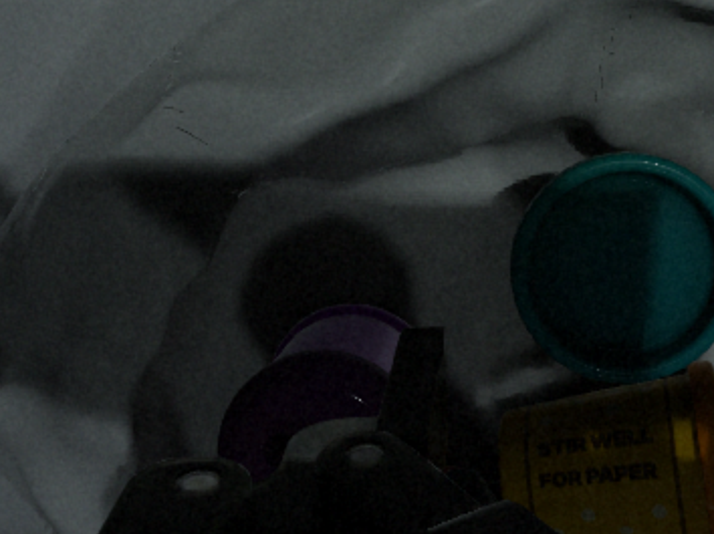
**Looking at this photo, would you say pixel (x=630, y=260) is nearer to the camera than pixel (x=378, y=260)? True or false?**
True.

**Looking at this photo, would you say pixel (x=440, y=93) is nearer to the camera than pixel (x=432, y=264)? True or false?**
True.

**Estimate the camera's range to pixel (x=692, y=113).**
0.223 m.

